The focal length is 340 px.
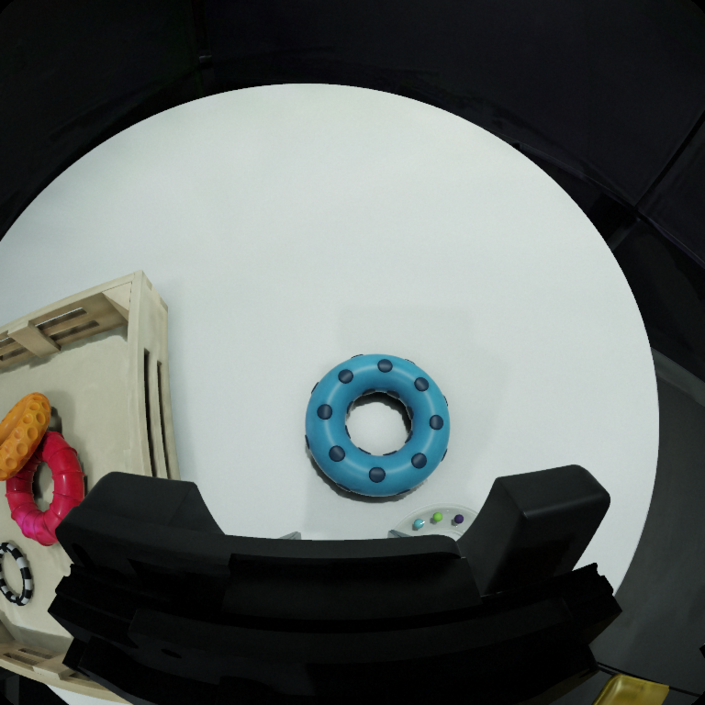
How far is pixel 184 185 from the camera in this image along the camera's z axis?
1.099ft

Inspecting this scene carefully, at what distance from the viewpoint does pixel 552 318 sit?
0.282m

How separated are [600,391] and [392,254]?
0.774 ft

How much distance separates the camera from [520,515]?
0.041 m

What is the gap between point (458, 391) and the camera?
24.7 cm

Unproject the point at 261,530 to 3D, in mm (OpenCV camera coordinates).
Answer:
(-61, 118, 198)

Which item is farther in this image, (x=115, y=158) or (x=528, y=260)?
(x=115, y=158)

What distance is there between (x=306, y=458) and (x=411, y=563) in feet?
0.639

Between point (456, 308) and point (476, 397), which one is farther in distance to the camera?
point (456, 308)

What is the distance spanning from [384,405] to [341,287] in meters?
0.106

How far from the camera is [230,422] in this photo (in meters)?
0.227

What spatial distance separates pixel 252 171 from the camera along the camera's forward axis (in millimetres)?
347

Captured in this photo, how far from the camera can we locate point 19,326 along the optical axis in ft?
0.622

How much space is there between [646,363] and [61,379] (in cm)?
58.8

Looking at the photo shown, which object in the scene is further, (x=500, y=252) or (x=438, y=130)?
(x=438, y=130)

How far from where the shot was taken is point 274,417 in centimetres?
23.1

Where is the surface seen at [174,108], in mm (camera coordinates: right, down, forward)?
(-322, -442, 439)

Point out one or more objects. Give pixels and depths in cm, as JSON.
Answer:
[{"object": "blue ring", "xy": [415, 393], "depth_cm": 21.8}, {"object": "orange ring", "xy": [16, 440], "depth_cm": 14.9}]
